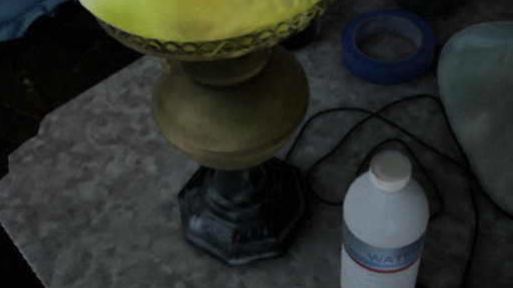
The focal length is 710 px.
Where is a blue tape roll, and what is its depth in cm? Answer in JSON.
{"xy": [417, 62], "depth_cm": 79.8}
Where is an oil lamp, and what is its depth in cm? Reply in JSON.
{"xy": [220, 99], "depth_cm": 55.5}
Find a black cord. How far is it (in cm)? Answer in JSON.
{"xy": [469, 171], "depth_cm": 71.6}
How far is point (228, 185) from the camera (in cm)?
67.2
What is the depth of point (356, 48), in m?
0.826
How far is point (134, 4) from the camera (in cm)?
41.7
